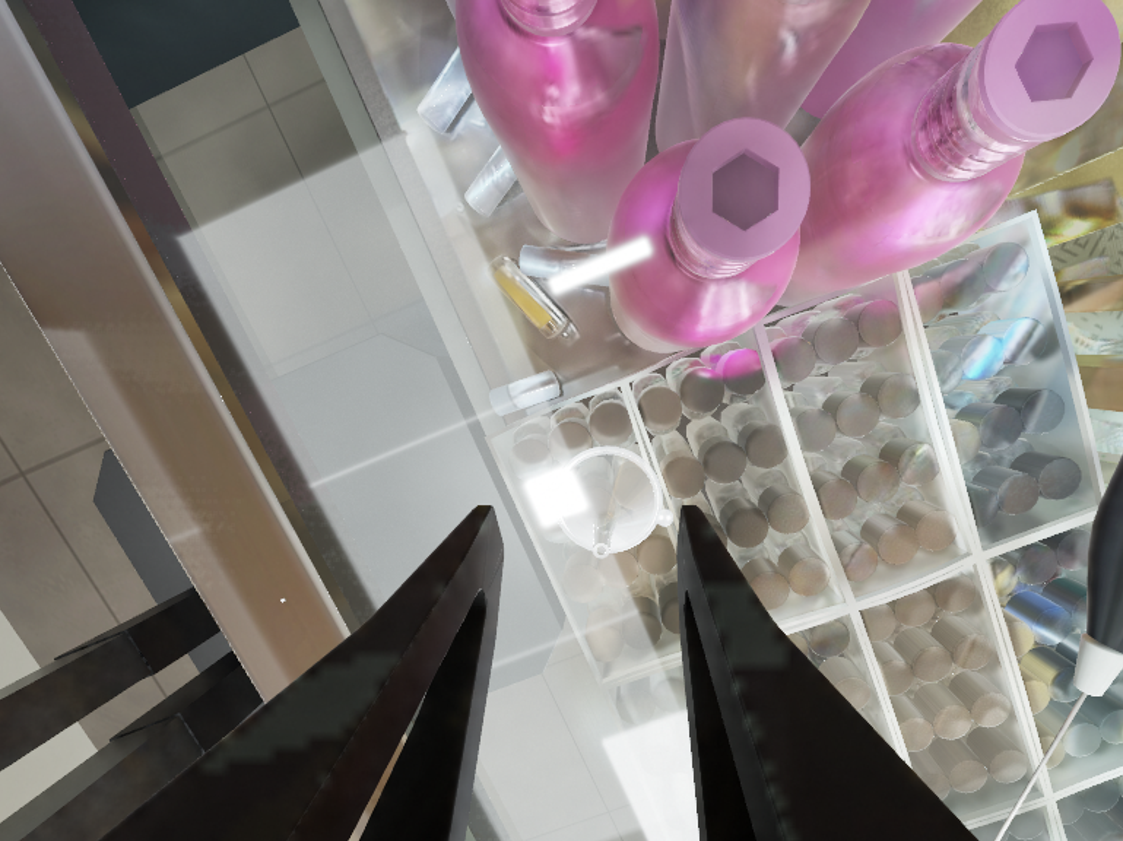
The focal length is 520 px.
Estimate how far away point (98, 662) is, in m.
0.452
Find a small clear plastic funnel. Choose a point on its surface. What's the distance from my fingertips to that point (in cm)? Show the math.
Where the fingertips would meet: at (588, 527), depth ≈ 10.0 cm
Small clear plastic funnel: at (608, 521), depth ≈ 11.4 cm
Ahead = object depth - fingertip depth = 11.4 - 10.0 = 1.4 cm
Right of the fingertips ≈ 0.3 cm
Down from the fingertips ≈ 0.1 cm
Straight-line distance = √(ahead² + right² + down²) = √(1.4² + 0.3² + 0.1²) = 1.4 cm
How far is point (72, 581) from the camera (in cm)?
109.8
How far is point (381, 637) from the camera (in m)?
0.062
